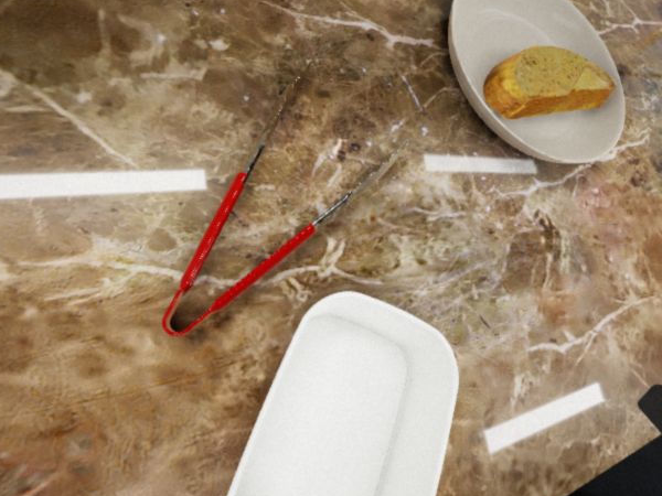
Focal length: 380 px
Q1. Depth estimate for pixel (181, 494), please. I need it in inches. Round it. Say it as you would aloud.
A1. ten inches

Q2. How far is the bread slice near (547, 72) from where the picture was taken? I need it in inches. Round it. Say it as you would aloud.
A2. fifteen inches

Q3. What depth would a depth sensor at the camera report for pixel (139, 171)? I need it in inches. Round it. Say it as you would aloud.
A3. eleven inches

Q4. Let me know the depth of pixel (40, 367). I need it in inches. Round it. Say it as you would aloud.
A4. nine inches

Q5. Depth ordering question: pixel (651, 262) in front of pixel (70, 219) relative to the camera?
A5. no

